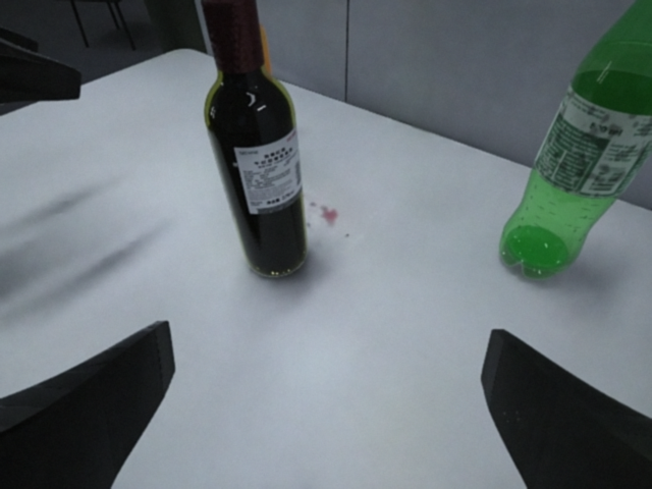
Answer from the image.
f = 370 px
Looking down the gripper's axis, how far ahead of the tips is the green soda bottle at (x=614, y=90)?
12.9 cm

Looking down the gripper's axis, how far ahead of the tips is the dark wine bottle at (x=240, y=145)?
13.7 cm

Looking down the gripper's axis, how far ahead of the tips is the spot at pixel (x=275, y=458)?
7.7 cm

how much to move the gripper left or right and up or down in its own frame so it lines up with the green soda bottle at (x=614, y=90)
right: 15.7 cm and up: 8.6 cm

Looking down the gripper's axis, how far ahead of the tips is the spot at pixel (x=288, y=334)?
15.6 cm

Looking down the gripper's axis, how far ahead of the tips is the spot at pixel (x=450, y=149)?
38.8 cm

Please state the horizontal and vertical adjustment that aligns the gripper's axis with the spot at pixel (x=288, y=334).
left: 3.7 cm and down: 9.6 cm

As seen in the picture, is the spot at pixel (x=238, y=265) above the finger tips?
yes

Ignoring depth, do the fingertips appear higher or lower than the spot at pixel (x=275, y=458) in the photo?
higher

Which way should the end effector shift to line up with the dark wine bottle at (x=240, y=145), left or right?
left

